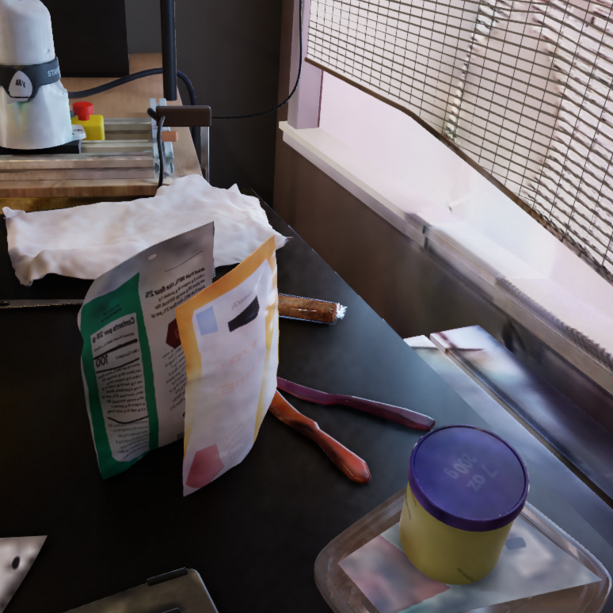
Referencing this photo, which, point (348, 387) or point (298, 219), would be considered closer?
point (348, 387)

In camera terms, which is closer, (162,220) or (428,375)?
(428,375)

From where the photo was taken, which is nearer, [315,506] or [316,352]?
[315,506]

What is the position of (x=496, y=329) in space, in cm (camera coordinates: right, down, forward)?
(41.7, 5.2, 160.2)

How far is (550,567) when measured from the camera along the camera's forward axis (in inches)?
19.56

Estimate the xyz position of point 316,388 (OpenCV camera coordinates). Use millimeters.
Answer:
(10, 87, 763)

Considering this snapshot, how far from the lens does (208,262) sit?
0.638 m

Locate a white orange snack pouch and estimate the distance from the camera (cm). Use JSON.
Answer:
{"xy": [236, 306], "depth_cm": 58.0}

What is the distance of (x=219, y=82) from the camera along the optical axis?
2390 millimetres

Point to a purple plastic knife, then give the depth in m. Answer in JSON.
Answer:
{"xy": [373, 407], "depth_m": 0.727}

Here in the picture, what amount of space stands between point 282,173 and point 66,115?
135.2 centimetres

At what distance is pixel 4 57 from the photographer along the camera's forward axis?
3.859 feet

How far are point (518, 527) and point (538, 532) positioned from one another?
1.4 cm

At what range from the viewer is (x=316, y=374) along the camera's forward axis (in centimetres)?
78.6

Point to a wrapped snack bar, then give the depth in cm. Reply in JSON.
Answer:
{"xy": [324, 314], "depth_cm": 86.7}

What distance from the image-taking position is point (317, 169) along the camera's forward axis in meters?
2.306

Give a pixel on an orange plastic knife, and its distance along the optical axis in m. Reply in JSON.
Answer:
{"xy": [286, 416], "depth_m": 0.712}

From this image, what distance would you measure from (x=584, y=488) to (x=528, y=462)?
0.287 ft

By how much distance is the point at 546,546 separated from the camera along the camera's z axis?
0.513 m

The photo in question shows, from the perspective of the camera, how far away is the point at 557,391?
1.331 metres

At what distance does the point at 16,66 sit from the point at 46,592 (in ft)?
3.115
